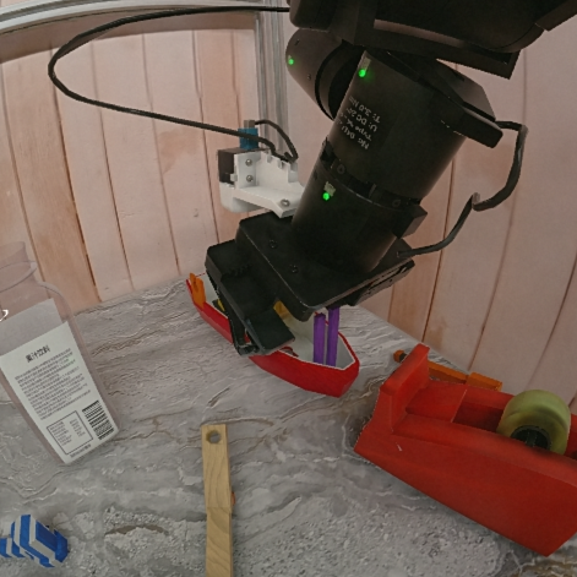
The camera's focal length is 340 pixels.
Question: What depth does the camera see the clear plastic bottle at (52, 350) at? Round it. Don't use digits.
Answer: Fifteen centimetres.

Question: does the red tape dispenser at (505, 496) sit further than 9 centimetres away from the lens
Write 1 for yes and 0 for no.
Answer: 1

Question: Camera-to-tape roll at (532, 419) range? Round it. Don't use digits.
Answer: Thirteen centimetres.

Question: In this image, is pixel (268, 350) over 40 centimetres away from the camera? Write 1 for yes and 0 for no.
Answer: 0

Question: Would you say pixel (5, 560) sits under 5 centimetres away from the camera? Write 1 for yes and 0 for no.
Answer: 0

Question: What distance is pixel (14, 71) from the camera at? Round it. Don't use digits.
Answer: Twenty-four centimetres.

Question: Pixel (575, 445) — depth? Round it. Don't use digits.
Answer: Thirteen centimetres.

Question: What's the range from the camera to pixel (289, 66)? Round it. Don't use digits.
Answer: Eighteen centimetres.

